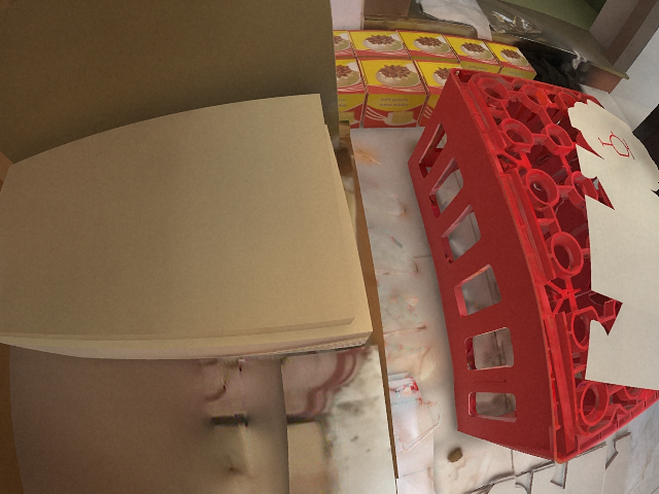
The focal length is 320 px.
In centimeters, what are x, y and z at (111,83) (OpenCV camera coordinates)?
(-14.7, -11.0, 15.9)

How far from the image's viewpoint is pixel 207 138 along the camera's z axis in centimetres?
17.1

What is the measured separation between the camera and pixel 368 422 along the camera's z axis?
0.206 metres

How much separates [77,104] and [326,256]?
21.1 cm

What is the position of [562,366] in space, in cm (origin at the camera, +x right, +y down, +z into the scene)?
(19.3, 9.9, 20.0)

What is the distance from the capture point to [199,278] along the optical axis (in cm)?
14.0

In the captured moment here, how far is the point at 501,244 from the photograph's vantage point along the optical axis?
10.80 inches

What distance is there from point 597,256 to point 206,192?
0.331 meters

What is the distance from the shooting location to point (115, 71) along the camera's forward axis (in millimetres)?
151

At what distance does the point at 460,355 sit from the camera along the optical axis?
370mm

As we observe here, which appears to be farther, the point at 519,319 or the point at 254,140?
the point at 519,319

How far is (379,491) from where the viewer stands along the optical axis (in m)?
0.185

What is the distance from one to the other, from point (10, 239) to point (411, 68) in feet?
1.985

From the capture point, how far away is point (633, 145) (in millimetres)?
298

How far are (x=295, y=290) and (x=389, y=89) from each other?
0.449 m

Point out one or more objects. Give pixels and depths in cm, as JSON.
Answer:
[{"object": "red crate", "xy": [516, 124], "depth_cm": 29.0}, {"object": "shiny plastic bag", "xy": [516, 20], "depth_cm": 57.3}, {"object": "food box", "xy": [393, 91], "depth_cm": 47.1}]

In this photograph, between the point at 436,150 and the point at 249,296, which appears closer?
the point at 249,296
